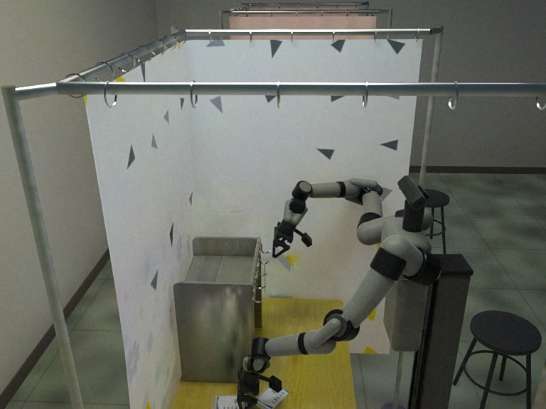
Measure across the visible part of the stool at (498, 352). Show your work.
Physical size ~ 40.9 cm
Edge pixels: (492, 393), (505, 311)
Size in pixels = sqrt((505 - 492)**2 + (393 - 311)**2) = 83 px
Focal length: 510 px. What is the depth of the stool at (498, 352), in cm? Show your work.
Distance from the camera = focal length * physical size / size in pixels = 510 * 40.9 / 83 = 251.3 cm
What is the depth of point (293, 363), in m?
1.867
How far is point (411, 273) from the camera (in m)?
1.386
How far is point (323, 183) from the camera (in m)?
1.901
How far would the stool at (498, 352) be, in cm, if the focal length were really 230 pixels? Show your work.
Distance from the camera = focal length * physical size / size in pixels = 230 * 40.9 / 83 = 113.3 cm
